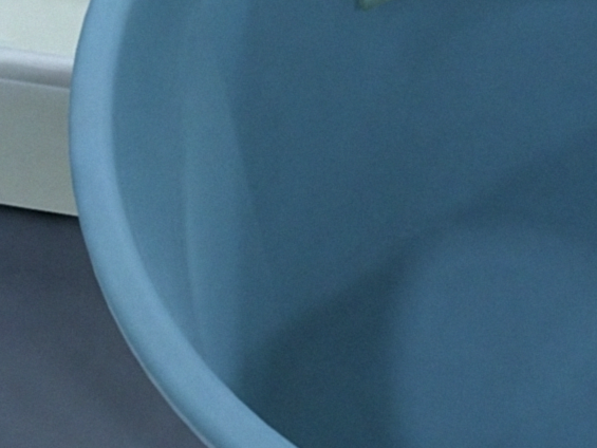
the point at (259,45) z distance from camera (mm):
480
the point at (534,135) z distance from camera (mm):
583
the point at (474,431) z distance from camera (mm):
596
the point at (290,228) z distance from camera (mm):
565
